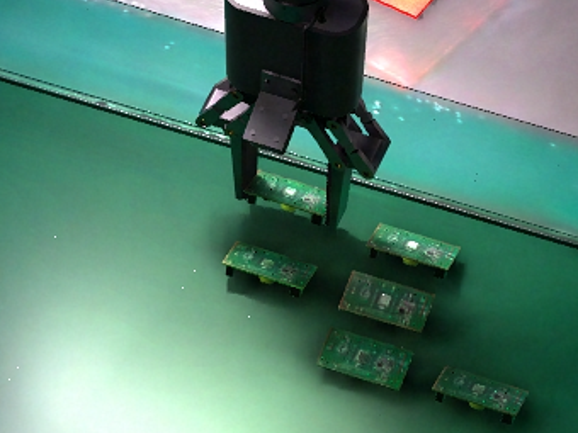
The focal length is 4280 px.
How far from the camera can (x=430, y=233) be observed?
284.1 cm

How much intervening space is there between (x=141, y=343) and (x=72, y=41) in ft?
0.87

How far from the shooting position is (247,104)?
2.78 meters

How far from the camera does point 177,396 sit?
275.1cm

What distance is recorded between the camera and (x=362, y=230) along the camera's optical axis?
2.84m

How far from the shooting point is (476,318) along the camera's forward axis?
279.5 cm

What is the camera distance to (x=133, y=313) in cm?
279.4

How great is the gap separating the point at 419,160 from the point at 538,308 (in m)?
0.14

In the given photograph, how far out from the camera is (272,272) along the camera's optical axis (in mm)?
2796

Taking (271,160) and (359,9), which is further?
(271,160)

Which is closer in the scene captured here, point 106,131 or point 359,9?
point 359,9

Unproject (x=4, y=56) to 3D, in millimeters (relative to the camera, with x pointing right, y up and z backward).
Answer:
(-195, 109, -2929)

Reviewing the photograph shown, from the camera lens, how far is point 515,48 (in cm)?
293.9

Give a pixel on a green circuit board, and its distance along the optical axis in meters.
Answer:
(286, 187), 2.825 meters

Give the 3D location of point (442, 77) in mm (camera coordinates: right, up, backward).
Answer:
(105, 95, -2921)

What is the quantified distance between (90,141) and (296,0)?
0.29m

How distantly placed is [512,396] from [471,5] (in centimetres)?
34.6

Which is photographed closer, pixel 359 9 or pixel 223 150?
pixel 359 9
